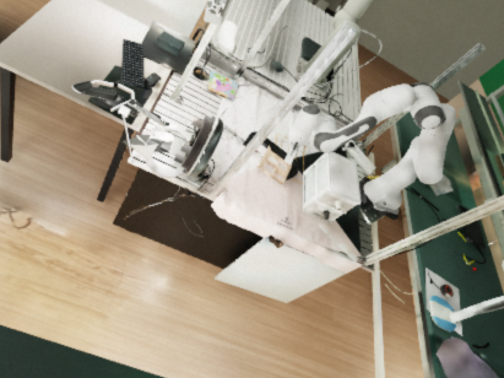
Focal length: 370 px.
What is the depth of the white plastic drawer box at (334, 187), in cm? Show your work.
Physical size ~ 26.0 cm
Edge pixels: (302, 187), (358, 187)
Size in the image = 358 - 302 = 56 px
Distance from the camera = focal length * physical size / size in the image = 370 * 26.0 / 56 = 171.8 cm
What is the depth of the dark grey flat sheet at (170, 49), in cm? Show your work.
Physical size ~ 23.7 cm
Edge pixels: (144, 36), (188, 58)
Size in the image = sqrt((188 - 144)**2 + (58 - 36)**2) = 49 px
Distance from the camera = focal length * physical size / size in the image = 370 * 23.7 / 49 = 179.0 cm
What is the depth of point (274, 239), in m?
1.614
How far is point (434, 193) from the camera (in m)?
2.296
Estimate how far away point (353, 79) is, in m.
2.507
